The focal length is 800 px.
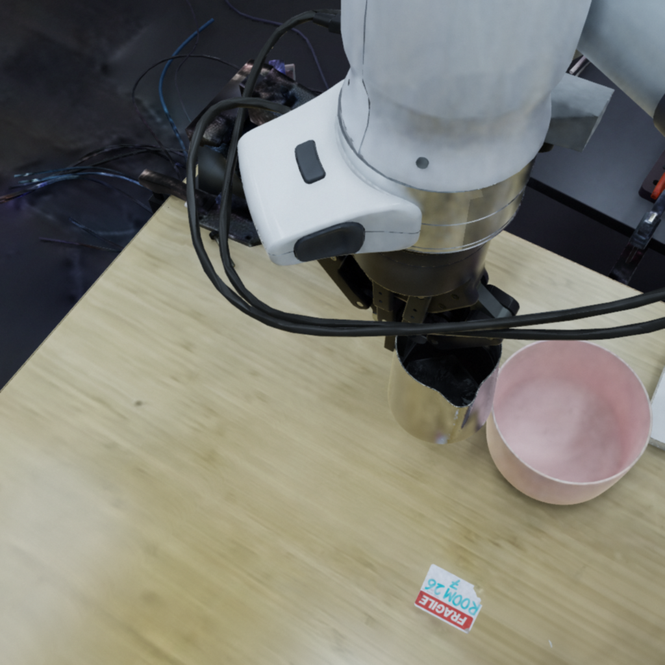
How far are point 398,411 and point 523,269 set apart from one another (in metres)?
0.30

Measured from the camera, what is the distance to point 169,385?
0.75m

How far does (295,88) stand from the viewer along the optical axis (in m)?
0.72

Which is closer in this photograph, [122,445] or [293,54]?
[122,445]

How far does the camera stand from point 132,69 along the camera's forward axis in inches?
78.84

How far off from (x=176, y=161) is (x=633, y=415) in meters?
1.43

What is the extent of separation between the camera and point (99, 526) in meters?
0.69

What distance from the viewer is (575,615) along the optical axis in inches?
25.03

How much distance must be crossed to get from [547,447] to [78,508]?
416mm

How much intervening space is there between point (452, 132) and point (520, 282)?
0.51 m

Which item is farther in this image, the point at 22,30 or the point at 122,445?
the point at 22,30

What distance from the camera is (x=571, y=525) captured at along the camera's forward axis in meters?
0.67

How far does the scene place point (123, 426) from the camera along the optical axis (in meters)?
0.73

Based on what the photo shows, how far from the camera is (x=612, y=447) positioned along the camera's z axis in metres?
0.69

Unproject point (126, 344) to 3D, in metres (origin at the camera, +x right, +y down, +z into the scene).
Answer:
(-0.200, 0.012, 0.773)

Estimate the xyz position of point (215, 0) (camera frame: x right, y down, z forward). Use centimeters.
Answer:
(-30.8, -87.7, 210.6)

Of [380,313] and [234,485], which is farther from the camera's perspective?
[234,485]
